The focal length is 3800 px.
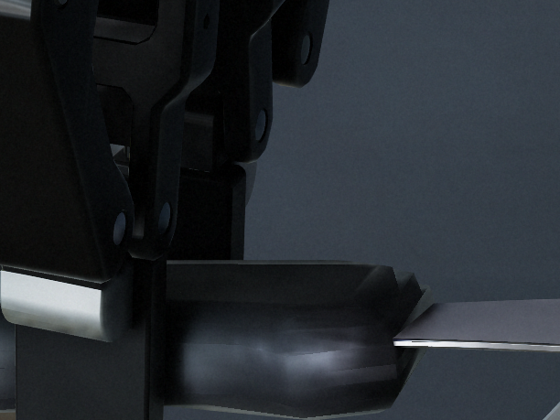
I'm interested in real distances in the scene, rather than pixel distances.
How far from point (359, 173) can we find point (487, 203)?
0.095ft

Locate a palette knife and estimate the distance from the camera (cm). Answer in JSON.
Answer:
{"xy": [324, 319], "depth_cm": 55.8}

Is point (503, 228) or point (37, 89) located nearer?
point (37, 89)

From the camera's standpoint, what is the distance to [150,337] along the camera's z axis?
1.835 feet

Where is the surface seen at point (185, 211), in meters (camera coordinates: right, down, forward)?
(-0.015, 0.000, 0.587)

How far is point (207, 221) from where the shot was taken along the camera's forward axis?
58.6 cm

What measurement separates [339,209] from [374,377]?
235 millimetres

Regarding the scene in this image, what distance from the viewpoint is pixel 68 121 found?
19.92 inches

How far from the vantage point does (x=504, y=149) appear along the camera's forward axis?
0.77 meters

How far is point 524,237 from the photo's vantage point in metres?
0.77

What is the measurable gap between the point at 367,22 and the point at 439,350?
0.07m

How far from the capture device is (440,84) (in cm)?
76.9

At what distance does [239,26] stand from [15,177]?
0.07m

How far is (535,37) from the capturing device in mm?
755

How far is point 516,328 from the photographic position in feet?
1.82

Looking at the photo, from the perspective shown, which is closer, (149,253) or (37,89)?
(37,89)

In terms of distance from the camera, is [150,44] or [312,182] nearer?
[150,44]

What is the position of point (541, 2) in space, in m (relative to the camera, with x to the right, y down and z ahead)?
(0.052, -0.041, 0.752)
